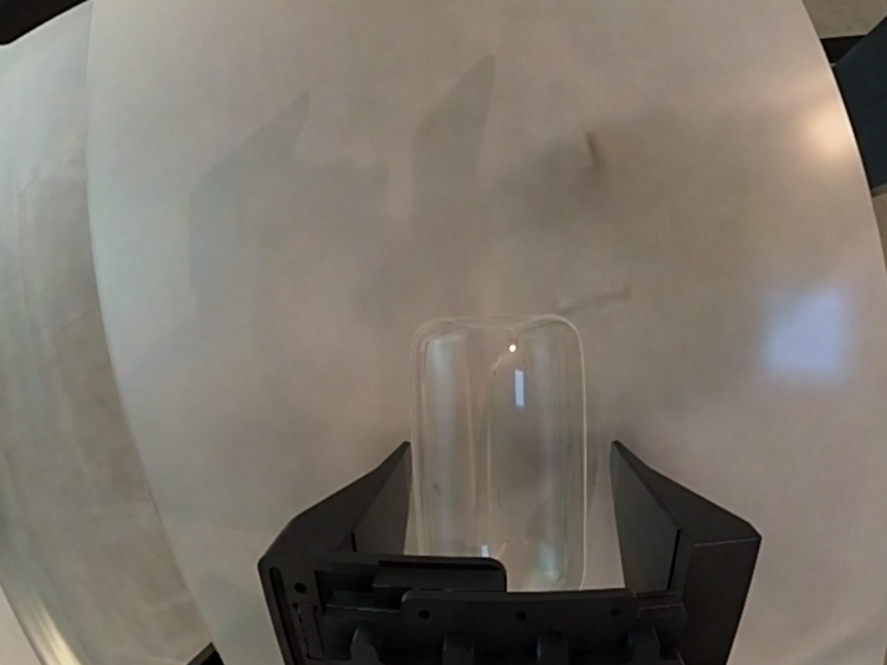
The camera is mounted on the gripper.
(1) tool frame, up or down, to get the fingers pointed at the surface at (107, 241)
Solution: up
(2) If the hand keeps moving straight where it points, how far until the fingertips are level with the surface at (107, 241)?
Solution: 2.7 inches
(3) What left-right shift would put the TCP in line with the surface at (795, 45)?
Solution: right: 4.9 inches
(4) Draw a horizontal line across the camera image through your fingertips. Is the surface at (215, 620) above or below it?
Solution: below
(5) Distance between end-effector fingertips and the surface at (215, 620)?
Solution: 9.5 inches
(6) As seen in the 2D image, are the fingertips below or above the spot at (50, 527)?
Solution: above
